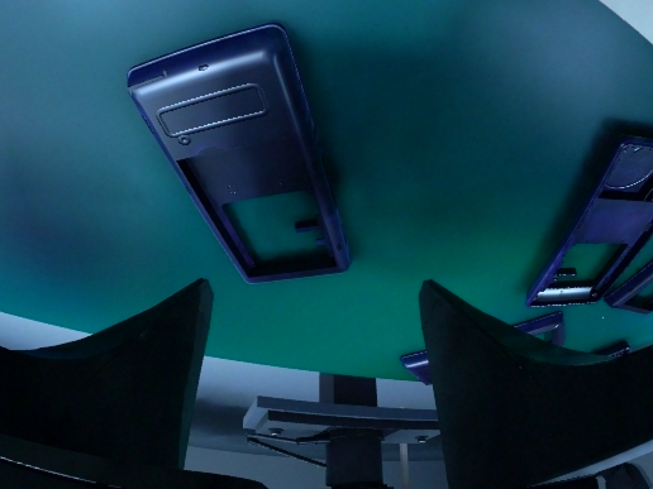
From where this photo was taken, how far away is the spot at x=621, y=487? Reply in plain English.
Measured from the camera, the spot at x=621, y=487 is 44.5 cm away.
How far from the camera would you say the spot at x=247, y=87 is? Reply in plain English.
From where the picture was taken, the spot at x=247, y=87 is about 12.0 cm away.
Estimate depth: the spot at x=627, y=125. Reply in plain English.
The spot at x=627, y=125 appears at a camera distance of 13.8 cm.
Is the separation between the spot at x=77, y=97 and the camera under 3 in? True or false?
false
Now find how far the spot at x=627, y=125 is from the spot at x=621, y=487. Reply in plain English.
distance from the spot at x=621, y=487 to the spot at x=627, y=125 is roughly 60.4 cm
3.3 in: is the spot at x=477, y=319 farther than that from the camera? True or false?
true
